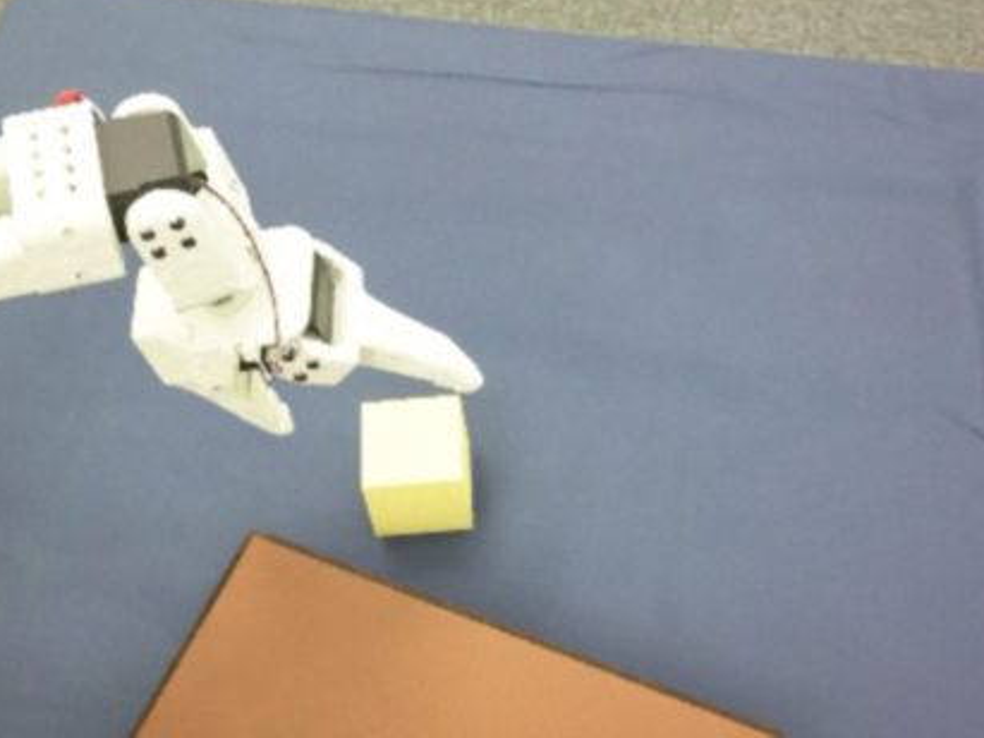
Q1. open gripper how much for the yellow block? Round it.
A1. 0.04 meters.

